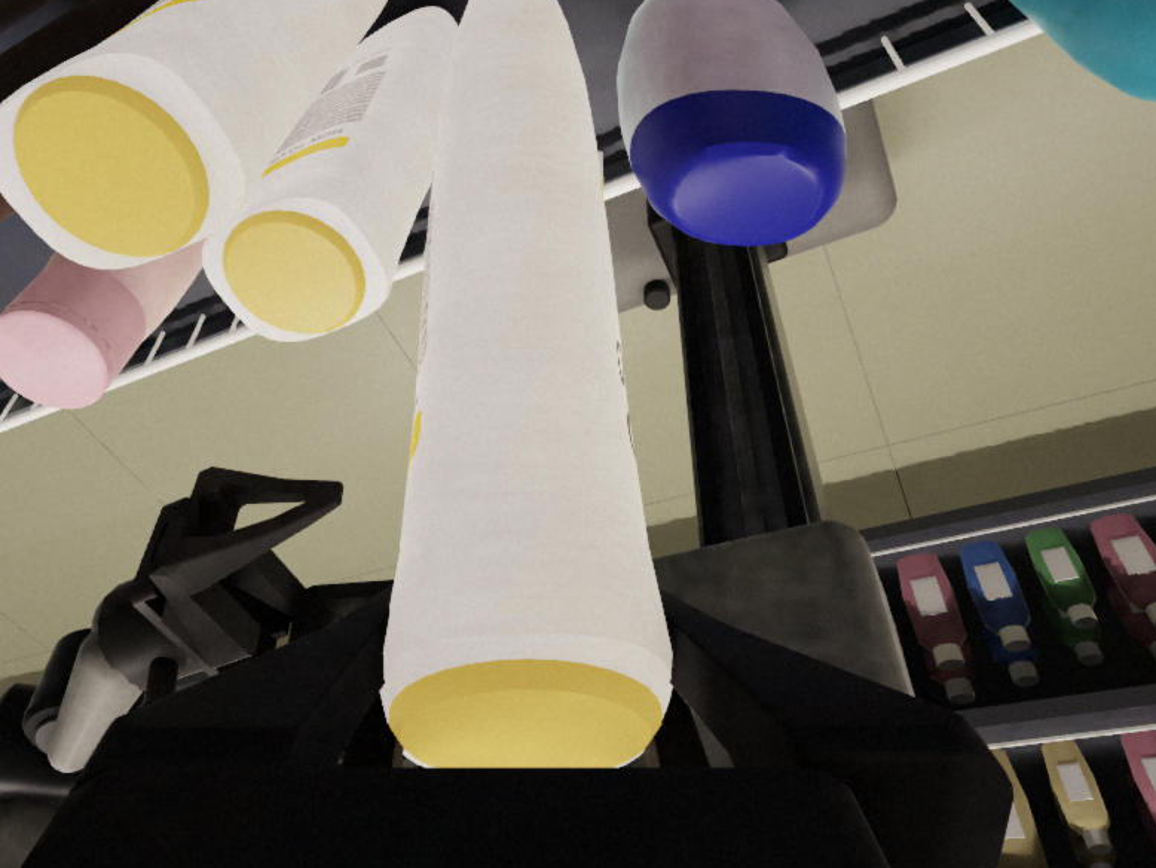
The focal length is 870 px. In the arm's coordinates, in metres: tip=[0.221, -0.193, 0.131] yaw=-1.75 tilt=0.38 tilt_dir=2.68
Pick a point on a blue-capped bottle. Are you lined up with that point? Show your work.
Blue-capped bottle: pixel (764, 54)
Going straight down, the gripper lands at: (561, 240)
Gap right in the image ≈ 0.057 m
Gap up in the image ≈ 0.044 m
Image right, in the arm's axes = (cos(yaw), sin(yaw)) = (cos(-1.75), sin(-1.75)) = (-0.178, -0.984)
Image up, in the arm's axes = (-sin(yaw), cos(yaw)) = (0.984, -0.178)
Move = gap right * image right + gap up * image up = 0.057 * (-0.178, -0.984) + 0.044 * (0.984, -0.178) = (0.033, -0.064) m
Goal = tip + move = (0.221, -0.193) + (0.033, -0.064) = (0.254, -0.257) m
Length of the move = sqrt(0.033^2 + (-0.064)^2) = 0.072 m
Lined up (within 0.02 m)? 0.072 >= 0.02, so no
